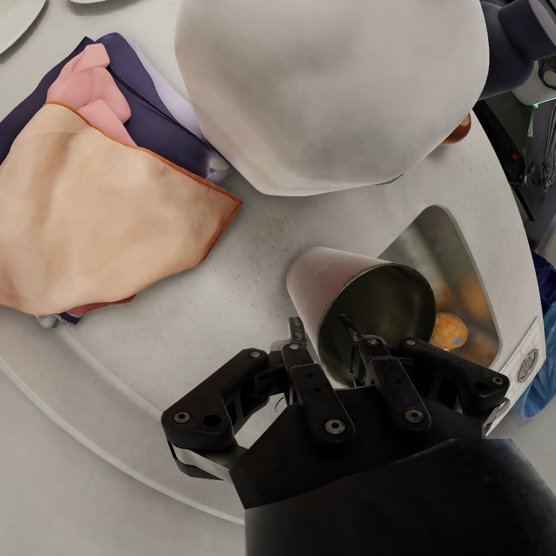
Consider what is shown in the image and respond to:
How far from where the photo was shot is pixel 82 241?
0.569ft

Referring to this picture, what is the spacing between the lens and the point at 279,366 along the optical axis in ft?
0.39

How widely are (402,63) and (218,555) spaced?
0.41m

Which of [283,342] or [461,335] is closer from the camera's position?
[283,342]

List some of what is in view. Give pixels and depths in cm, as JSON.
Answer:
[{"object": "orange cloth", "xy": [65, 192], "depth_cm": 16.9}]

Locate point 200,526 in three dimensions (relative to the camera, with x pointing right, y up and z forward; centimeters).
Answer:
(-8.7, -28.4, 21.3)

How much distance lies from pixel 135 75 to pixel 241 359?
27.6 cm

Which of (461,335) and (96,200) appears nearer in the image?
(96,200)

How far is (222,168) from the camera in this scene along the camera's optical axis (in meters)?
0.24

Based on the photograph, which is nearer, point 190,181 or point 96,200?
point 96,200

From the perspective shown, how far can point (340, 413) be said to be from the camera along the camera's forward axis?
2.91 inches

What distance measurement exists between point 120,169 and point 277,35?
178mm

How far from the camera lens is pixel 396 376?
8.9 cm

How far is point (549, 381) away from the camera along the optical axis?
0.70m

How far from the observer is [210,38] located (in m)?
0.07

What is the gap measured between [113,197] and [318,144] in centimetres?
16.9

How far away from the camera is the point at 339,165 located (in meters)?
0.10

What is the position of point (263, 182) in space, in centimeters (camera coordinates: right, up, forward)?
(-1.0, 6.9, 18.9)
